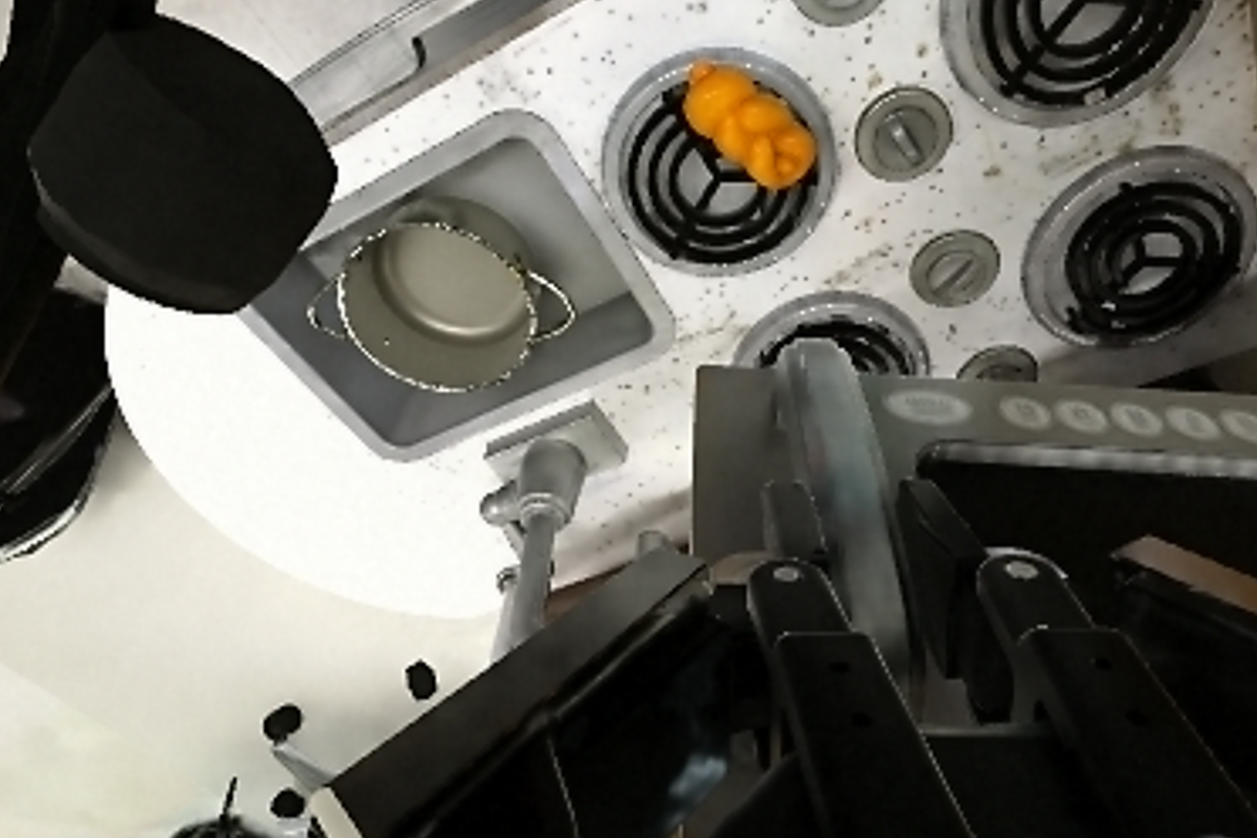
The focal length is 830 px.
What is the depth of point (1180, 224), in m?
0.488
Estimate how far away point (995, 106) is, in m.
0.442
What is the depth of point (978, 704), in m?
0.127
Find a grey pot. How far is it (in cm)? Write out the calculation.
Pixel: (417, 322)
Opposite edges: (375, 363), (523, 233)
Size in pixels = √((523 − 375)² + (363 − 233)²) = 197 px
Real size ≈ 13.6 cm
Distance from the camera = focal length × real size / size in pixels = 830 × 13.6 / 197 = 57.3 cm
